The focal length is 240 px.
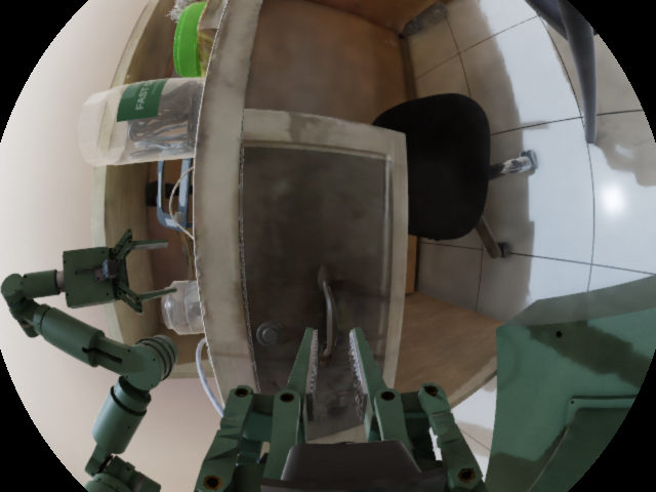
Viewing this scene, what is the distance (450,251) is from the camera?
0.866 meters

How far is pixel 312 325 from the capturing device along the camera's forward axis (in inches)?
8.12

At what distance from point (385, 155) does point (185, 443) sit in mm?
1348

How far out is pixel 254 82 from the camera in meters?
0.674

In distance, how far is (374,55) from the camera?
83.2cm

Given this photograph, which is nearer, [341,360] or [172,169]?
[341,360]

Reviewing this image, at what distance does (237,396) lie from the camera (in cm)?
8.0

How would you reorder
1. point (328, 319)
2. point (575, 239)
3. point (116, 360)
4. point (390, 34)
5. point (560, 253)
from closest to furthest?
1. point (328, 319)
2. point (116, 360)
3. point (575, 239)
4. point (560, 253)
5. point (390, 34)

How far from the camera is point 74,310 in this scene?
1.618 feet

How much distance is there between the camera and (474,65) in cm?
60.0

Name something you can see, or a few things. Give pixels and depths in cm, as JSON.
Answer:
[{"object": "clear jar", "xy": [145, 134], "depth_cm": 15.8}, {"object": "office chair", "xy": [462, 179], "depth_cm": 44.0}, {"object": "pale charging cable", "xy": [213, 398], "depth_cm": 12.0}]

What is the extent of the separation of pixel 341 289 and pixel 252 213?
0.339 ft

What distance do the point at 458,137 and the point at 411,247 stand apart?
63.0 centimetres

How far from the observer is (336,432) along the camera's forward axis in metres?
0.235

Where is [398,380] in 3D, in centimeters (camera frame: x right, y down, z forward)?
(14.9, 28.6, 43.2)

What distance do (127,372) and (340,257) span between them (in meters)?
0.346

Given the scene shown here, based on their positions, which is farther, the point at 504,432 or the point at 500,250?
the point at 500,250

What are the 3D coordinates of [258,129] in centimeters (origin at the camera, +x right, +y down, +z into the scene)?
(-5.7, -9.5, 17.2)
